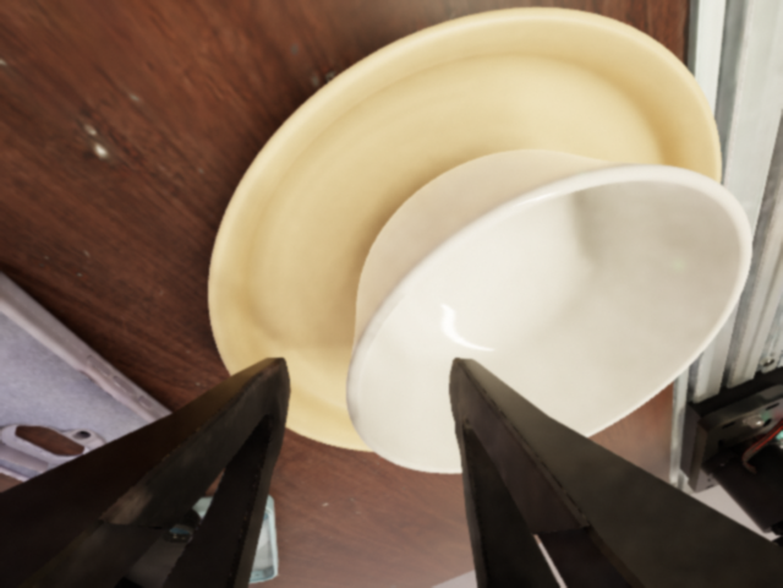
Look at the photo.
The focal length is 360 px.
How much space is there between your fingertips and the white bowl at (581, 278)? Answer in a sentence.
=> Measured at the fingertips, my distance to the white bowl is 103 mm.
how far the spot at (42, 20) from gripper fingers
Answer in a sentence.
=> From the end effector fingertips to the spot at (42, 20) it is 126 mm.
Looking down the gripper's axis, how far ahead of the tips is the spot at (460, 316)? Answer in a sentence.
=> The approach-axis offset between the TCP and the spot at (460, 316) is 62 mm.
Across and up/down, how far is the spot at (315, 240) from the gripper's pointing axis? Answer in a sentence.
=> The in-plane displacement from the gripper axis to the spot at (315, 240) amounts to 23 mm left and 24 mm up.
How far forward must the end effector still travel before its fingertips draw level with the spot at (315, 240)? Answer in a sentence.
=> Projected onto the approach axis, the distance from the fingertips to the spot at (315, 240) comes to 52 mm.
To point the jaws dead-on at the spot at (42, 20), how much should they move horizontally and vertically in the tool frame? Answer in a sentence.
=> To center the spot at (42, 20) on the tool axis, the gripper moves 83 mm left and 88 mm up.
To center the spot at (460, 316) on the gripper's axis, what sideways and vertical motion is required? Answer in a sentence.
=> The in-plane displacement from the gripper axis to the spot at (460, 316) amounts to 37 mm right and 15 mm down.
